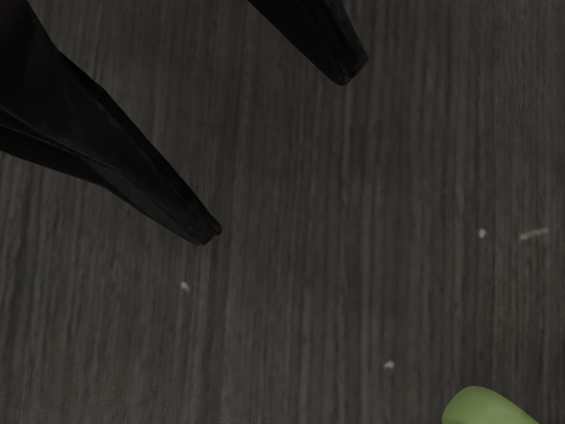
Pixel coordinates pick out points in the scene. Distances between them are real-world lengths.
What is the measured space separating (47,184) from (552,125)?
177 millimetres

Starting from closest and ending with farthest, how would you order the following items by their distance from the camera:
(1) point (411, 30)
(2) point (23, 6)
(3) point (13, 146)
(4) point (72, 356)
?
1. (2) point (23, 6)
2. (3) point (13, 146)
3. (4) point (72, 356)
4. (1) point (411, 30)

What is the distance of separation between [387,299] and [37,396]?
0.394 feet

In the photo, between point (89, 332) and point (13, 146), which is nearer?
point (13, 146)

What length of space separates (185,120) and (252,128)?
2.4 cm

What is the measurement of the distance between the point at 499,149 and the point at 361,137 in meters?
0.05

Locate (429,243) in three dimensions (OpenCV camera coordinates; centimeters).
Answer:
(5.0, 1.1, 48.0)

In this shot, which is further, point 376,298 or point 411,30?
point 411,30

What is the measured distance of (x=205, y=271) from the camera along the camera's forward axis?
476mm

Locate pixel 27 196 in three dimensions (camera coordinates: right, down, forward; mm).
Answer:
(-88, -5, 485)

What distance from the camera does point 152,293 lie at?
0.47 metres

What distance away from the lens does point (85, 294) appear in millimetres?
474

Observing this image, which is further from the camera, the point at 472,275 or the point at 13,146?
the point at 472,275

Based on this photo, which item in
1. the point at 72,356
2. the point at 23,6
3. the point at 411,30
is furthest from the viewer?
the point at 411,30

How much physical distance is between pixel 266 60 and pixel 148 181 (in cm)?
17.4

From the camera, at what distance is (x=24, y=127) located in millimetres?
337

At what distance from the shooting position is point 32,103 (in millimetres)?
303

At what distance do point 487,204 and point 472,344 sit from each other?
0.164 ft

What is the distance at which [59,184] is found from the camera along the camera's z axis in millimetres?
486

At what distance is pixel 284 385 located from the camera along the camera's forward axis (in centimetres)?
46.4

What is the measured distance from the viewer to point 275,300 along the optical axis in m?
0.47

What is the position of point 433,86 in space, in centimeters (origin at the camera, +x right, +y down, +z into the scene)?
(5.3, -4.4, 49.9)

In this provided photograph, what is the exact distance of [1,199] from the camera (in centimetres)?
48.4
